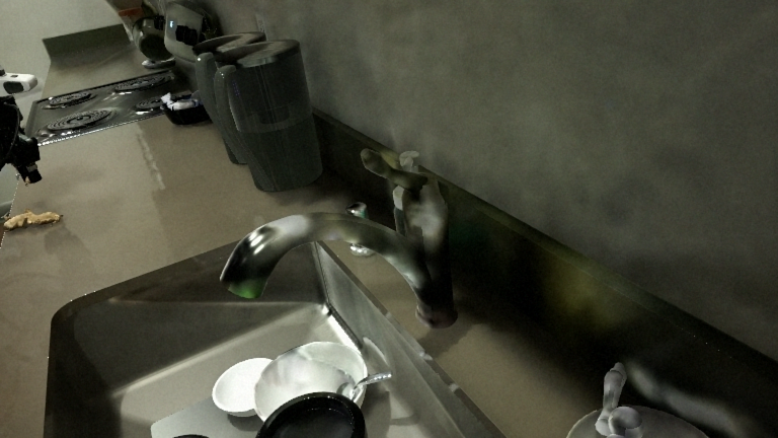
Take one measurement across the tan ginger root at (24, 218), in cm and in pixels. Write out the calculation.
Real size ≈ 9.9 cm
Edge pixels: (5, 222), (56, 213)
Apparent size = √((56 - 5)² + (222 - 213)²) = 52 px
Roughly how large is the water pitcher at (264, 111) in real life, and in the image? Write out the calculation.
Real size ≈ 23.7 cm
Edge pixels: (256, 66), (280, 191)
Apparent size = √((280 - 256)² + (191 - 66)²) = 127 px
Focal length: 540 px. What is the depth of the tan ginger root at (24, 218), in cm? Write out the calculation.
Distance = focal length × real size / apparent size = 540 × 9.9 / 52 = 102.8 cm
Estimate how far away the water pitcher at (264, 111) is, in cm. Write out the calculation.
Distance = focal length × real size / apparent size = 540 × 23.7 / 127 = 100.8 cm
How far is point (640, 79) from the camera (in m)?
0.407
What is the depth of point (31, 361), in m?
0.679
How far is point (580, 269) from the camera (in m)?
0.514
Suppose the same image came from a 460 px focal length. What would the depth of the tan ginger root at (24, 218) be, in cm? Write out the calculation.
Distance = focal length × real size / apparent size = 460 × 9.9 / 52 = 87.6 cm
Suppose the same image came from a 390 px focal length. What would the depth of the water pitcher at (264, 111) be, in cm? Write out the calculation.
Distance = focal length × real size / apparent size = 390 × 23.7 / 127 = 72.8 cm
